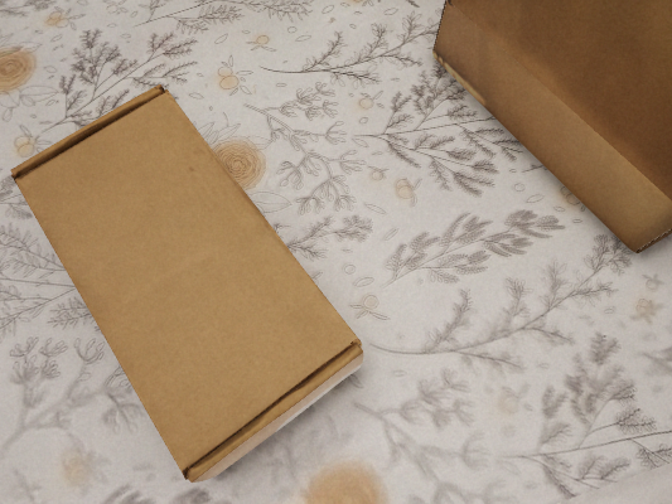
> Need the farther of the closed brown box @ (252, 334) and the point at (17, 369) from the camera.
point at (17, 369)
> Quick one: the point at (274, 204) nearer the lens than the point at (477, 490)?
no
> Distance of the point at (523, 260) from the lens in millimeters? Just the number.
289
